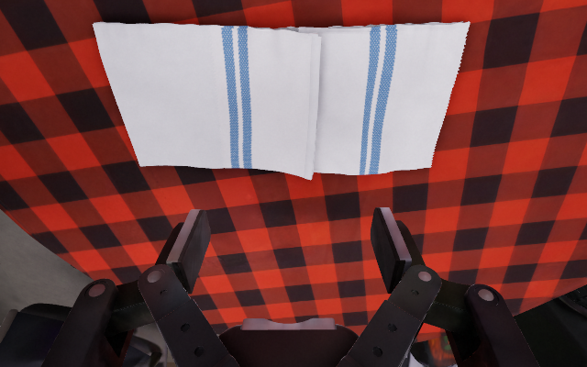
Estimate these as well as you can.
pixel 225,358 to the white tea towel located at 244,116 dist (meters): 0.23
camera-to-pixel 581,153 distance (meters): 0.31
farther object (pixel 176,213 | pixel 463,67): pixel 176,213
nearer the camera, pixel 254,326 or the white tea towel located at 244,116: pixel 254,326
